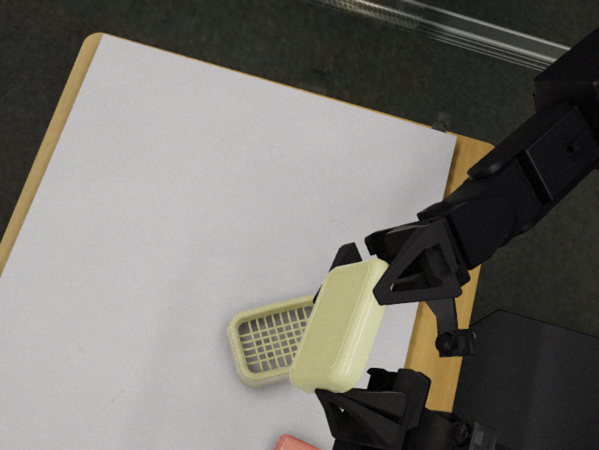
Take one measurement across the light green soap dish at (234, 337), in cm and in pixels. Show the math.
True span ≈ 9.2 cm
Opposite edges: (267, 304), (287, 379)
Span in the image = √((287 - 267)² + (379 - 304)²) = 78 px
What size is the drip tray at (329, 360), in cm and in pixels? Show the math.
True span ≈ 11.8 cm
Opposite edges: (319, 388), (368, 259)
Span in the image = √((368 - 319)² + (388 - 259)²) = 138 px
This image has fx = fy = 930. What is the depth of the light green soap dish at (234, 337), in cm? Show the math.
Distance from the camera = focal length · true span / span in the image = 930 · 9.2 / 78 = 109.7 cm
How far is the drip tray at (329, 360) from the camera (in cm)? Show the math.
Distance from the camera = focal length · true span / span in the image = 930 · 11.8 / 138 = 79.5 cm
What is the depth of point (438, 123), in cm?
129.9
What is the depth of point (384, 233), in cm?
88.1
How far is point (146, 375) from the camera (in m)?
1.099
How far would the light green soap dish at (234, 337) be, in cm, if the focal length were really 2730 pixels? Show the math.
Distance from the camera = focal length · true span / span in the image = 2730 · 9.2 / 78 = 322.0 cm
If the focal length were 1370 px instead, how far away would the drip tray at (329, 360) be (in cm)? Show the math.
Distance from the camera = focal length · true span / span in the image = 1370 · 11.8 / 138 = 117.1 cm
